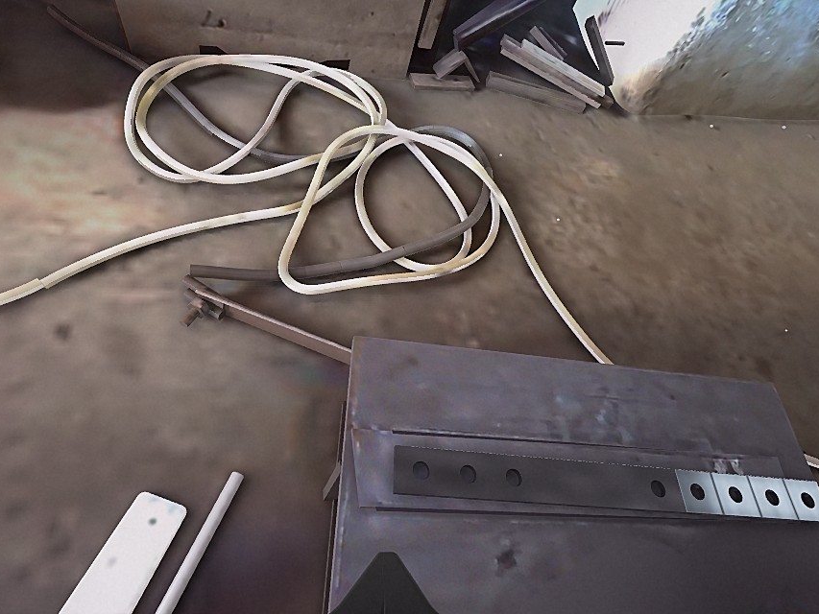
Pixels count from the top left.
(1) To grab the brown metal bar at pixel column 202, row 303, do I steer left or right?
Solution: left
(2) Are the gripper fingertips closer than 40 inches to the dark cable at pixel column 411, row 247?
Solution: Yes.
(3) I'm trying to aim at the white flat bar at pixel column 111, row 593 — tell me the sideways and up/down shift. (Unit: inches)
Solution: left 8 and down 6
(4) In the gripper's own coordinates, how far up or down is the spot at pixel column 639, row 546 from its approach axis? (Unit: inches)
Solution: down 5
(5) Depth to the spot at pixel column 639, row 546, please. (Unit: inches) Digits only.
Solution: 13
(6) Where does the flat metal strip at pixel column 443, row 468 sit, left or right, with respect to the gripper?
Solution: right
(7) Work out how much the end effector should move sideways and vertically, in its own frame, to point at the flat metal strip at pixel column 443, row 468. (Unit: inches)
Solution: right 1 and down 3
